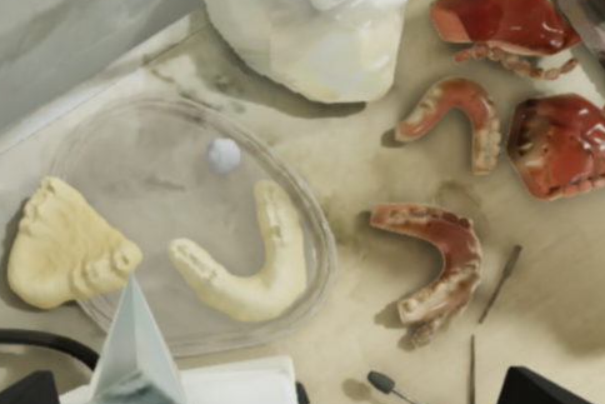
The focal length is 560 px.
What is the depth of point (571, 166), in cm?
27.8
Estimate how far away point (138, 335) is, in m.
0.19
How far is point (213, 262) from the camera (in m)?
0.28
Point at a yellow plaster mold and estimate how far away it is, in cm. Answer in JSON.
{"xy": [250, 292], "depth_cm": 27.4}
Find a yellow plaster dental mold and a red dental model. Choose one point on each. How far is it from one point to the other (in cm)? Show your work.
Yellow plaster dental mold: at (54, 239), depth ~ 28.1 cm
Red dental model: at (510, 21), depth ~ 27.2 cm
Gap in the image plane ~ 24.8 cm
Depth gap = 28.1 - 27.2 = 0.9 cm
Total distance = sqrt(gap in the image plane**2 + depth gap**2) = sqrt(24.8**2 + 0.9**2) = 24.8 cm
